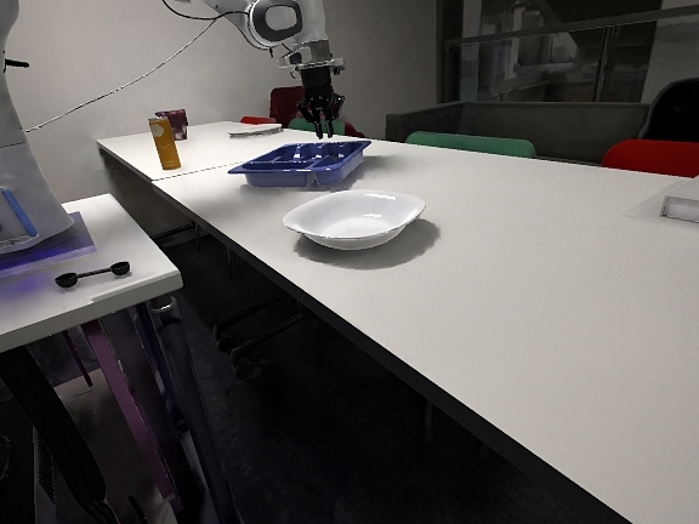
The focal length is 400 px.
Q1. The blue tray at x=280, y=166 and the white dish at x=352, y=231: which of them is farther from the lens?
A1. the blue tray

Q2. So how far away from us is the orange can at x=160, y=132 in this picture, in meters? Round it.
A2. 1.21m

Q3. How far does the camera sit from the point at x=473, y=391, in meters? Round it.
A3. 0.32m

Q4. Say which is more distant from the camera: the point at x=580, y=386 or the point at x=395, y=157.
A4. the point at x=395, y=157

Q5. What's the camera depth reading for the point at x=361, y=191, in meters? Round it.
A5. 0.72m

Q6. How far away from the viewer does the point at x=337, y=100 sit, in meters? Round it.
A6. 1.00m

Q7. distance camera the point at x=138, y=166
Answer in meters. Round it.
A7. 1.37m

